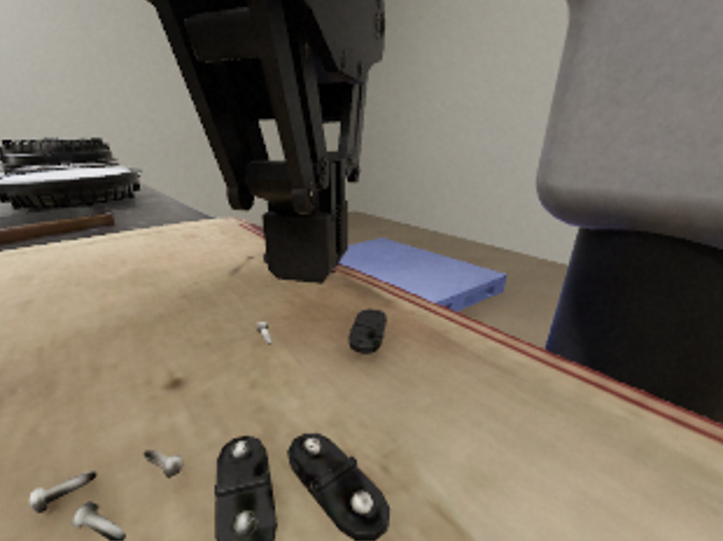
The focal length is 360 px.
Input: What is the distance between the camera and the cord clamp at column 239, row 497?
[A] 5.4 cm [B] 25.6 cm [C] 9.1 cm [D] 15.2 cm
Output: [A]
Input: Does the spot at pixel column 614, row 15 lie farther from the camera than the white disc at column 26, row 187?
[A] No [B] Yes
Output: [A]
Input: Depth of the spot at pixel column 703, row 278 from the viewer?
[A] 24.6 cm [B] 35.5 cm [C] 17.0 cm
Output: [A]
